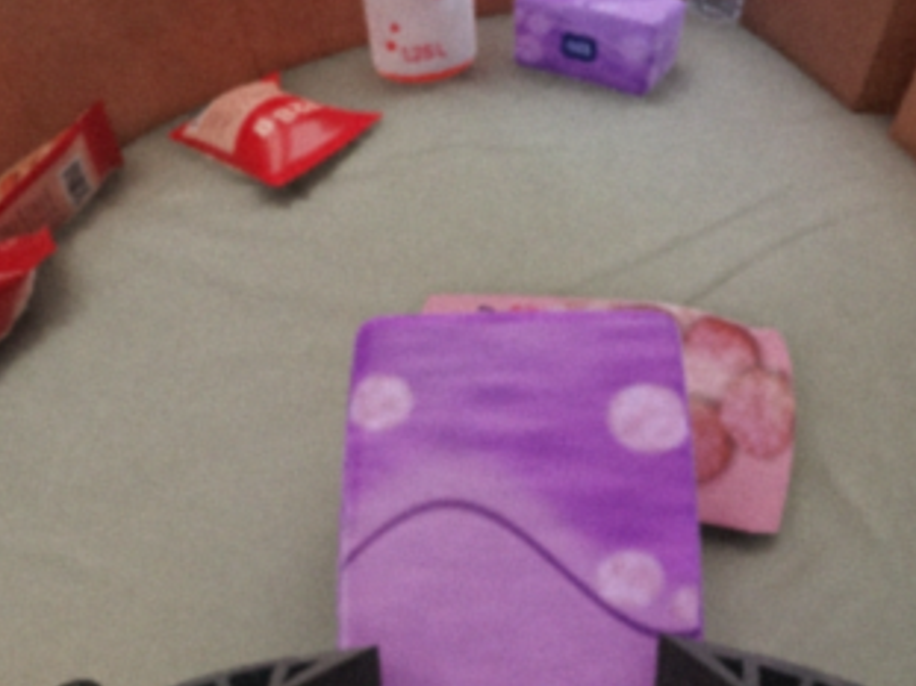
> How far from the camera would you say the purple pack at (x=631, y=54) is?
Roughly 35.5 cm from the viewpoint.
> up/down in my cam frame to face the red snack bag at (x=237, y=133)
Up, in its own frame.
> Operator question: how far should I jog the arm left/right and up/down to center on the purple pack at (x=631, y=54)?
It needs 8.5 cm right and 32.3 cm up.
> by how far is pixel (x=820, y=242) above or below the gripper axis in the wrist cam image
Approximately 16.1 cm up.
> Across and up/down, how far is pixel (x=649, y=549) from where the TCP is pointing?
Go 3.4 cm right and 2.1 cm up.
> The distance from the gripper fingertips to pixel (x=696, y=148) is what?
Approximately 36.8 cm.
